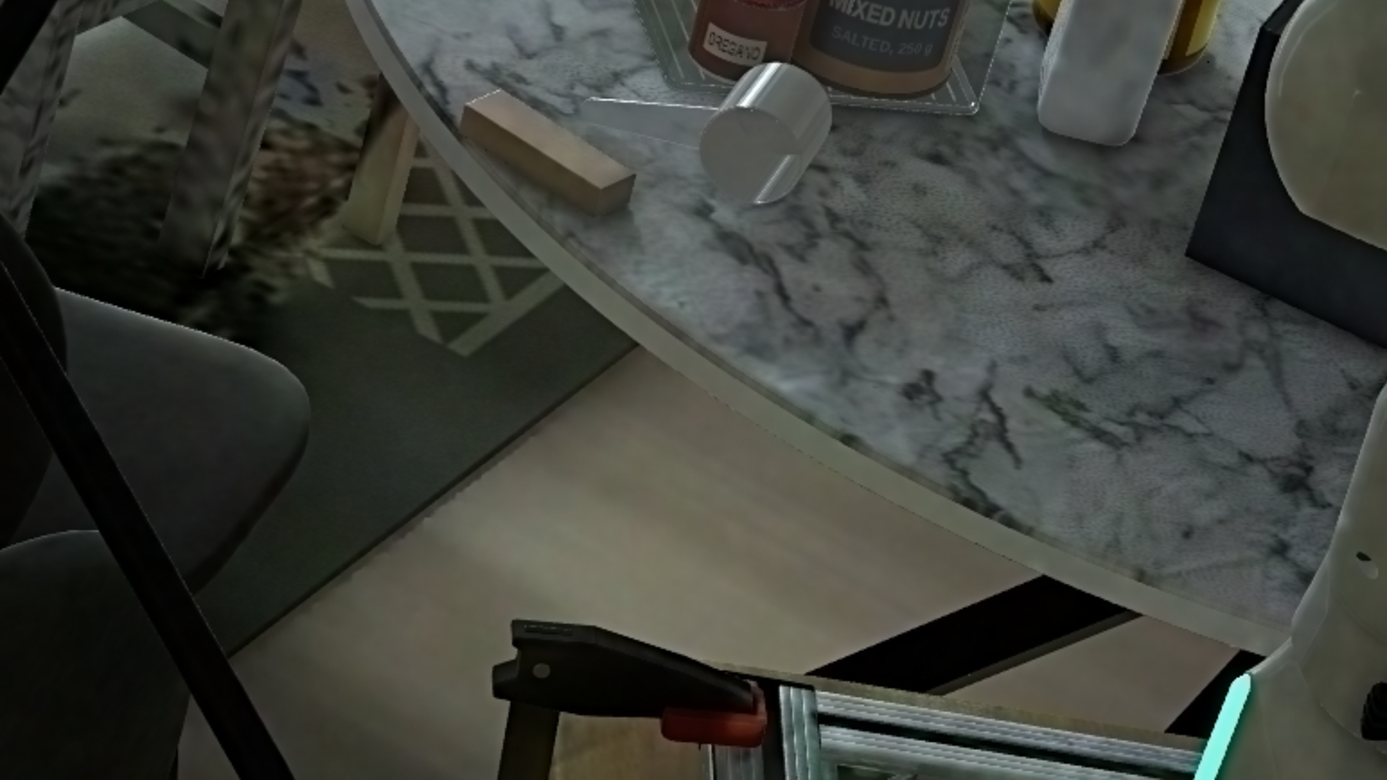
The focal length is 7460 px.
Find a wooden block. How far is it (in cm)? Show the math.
Position in the image: (498, 132)
Endpoints: (467, 103), (625, 202)
Apparent span = √((625 − 467)² + (202 − 103)²) = 186 px
True span ≈ 8.0 cm
Distance = focal length × true span / apparent span = 7460 × 8.0 / 186 = 320.9 cm
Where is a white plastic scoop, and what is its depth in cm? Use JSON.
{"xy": [739, 160], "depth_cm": 315.2}
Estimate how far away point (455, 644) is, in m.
4.157
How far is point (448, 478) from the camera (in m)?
4.283
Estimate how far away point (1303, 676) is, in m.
2.734
